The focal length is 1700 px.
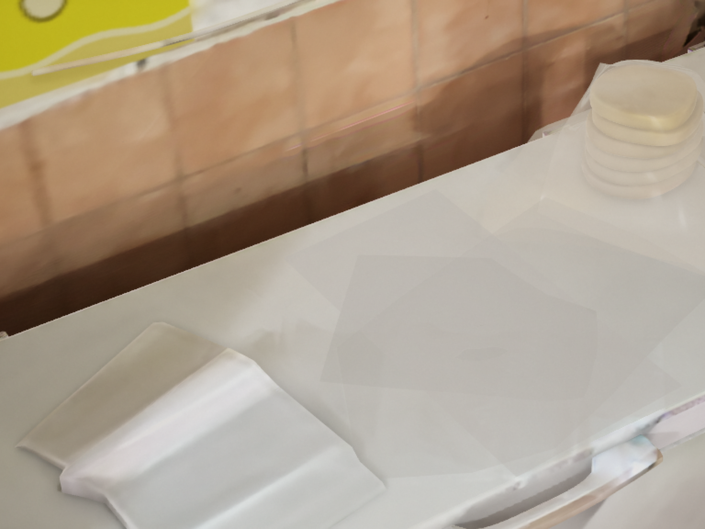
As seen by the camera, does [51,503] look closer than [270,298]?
Yes

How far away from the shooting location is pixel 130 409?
208.1 cm

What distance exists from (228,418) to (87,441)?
0.169 m

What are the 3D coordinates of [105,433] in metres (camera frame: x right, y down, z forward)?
(-0.296, 0.203, 2.049)

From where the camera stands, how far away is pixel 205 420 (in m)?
2.041

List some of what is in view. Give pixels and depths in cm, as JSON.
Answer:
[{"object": "translucent sheet", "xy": [523, 408], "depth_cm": 202.0}]

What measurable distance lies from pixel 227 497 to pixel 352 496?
14.4 cm

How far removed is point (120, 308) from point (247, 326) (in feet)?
0.583

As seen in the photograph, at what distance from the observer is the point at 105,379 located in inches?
83.85

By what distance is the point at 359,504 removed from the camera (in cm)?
193.9

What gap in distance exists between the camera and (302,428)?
202.8cm

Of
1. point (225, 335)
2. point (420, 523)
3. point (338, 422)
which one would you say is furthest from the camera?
point (225, 335)

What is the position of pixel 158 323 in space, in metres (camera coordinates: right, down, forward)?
(-0.251, 0.077, 2.211)

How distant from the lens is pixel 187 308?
2.241 meters

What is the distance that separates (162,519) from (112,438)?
14.1cm

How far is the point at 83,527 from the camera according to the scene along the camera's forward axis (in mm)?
1947

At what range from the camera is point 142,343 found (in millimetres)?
2179

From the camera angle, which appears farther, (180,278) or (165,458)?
(180,278)
